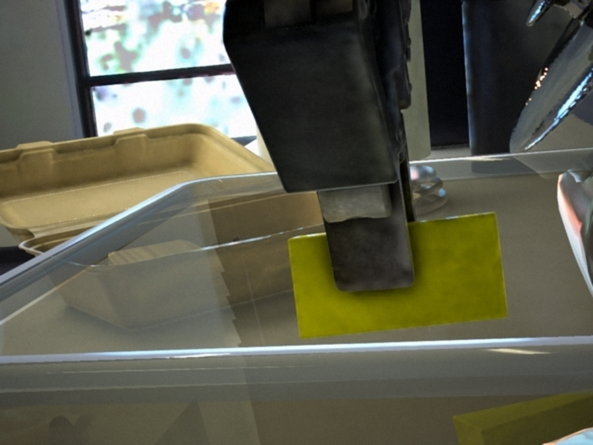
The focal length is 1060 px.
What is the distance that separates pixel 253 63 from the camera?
20.8 centimetres

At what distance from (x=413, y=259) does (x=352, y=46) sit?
0.332 ft

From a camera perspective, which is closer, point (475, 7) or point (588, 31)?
point (588, 31)

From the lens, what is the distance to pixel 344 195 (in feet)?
0.857

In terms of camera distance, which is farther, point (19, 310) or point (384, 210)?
point (19, 310)

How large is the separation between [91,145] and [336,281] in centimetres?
61.0

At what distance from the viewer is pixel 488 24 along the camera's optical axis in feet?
3.306

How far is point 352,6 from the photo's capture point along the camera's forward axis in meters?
0.200

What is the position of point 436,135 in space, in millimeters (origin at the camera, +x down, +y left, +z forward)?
(-104, -169, 1272)

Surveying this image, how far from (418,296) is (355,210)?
0.042 metres

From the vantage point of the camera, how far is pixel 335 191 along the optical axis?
0.261m

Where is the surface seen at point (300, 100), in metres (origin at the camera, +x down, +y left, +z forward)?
(-0.025, -0.001, 0.218)

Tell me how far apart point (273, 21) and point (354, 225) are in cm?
8.7

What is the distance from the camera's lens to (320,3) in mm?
202

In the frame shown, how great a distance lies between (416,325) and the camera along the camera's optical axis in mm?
293

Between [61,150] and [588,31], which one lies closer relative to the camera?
[588,31]

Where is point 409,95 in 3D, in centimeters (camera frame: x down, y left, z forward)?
(-3.5, -3.2, 29.5)

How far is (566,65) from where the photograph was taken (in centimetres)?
38.4

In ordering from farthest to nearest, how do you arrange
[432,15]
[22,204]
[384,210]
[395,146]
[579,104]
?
[432,15]
[22,204]
[579,104]
[384,210]
[395,146]

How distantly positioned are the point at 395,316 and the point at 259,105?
96 millimetres

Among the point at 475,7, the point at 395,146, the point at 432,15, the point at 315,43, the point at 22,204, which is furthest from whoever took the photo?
the point at 432,15

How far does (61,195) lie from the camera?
2.732ft

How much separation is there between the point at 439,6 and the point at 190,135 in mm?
455
